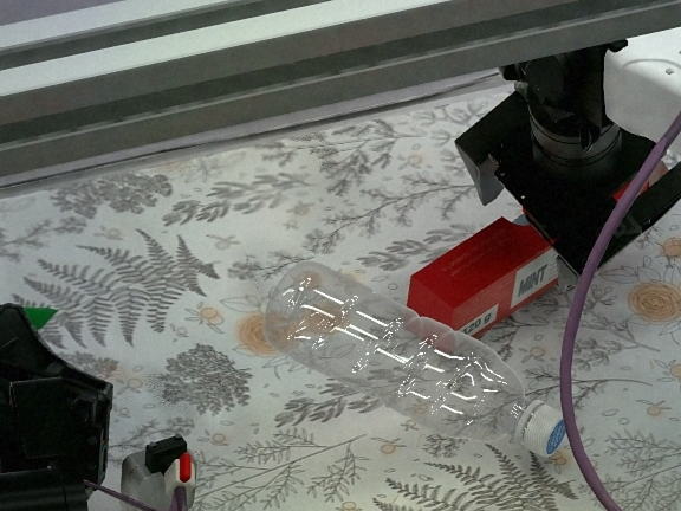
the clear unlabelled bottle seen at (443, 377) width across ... 0.06 metres
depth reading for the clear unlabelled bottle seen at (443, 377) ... 2.26 metres
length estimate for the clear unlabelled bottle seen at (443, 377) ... 0.19 metres
